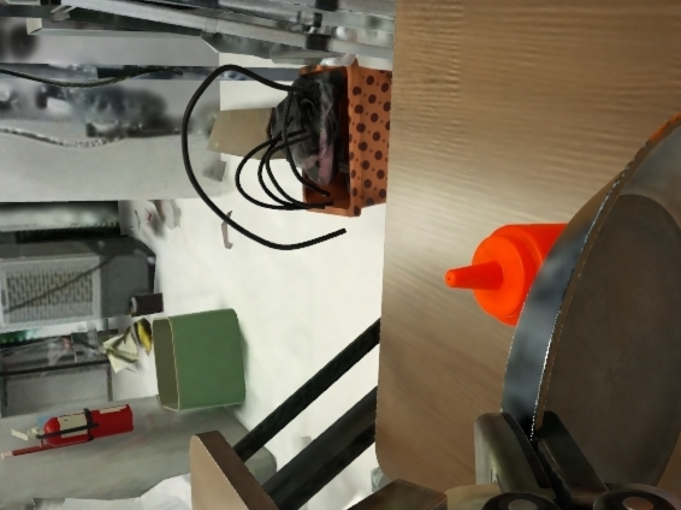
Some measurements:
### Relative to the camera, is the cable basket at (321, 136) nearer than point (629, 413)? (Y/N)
N

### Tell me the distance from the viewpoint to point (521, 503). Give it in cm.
Approximately 12.1 cm

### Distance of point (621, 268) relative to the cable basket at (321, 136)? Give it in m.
Approximately 1.466 m

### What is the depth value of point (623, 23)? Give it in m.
Approximately 0.343 m

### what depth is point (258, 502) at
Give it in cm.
Approximately 42.1 cm

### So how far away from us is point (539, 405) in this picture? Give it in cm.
Approximately 14.8 cm

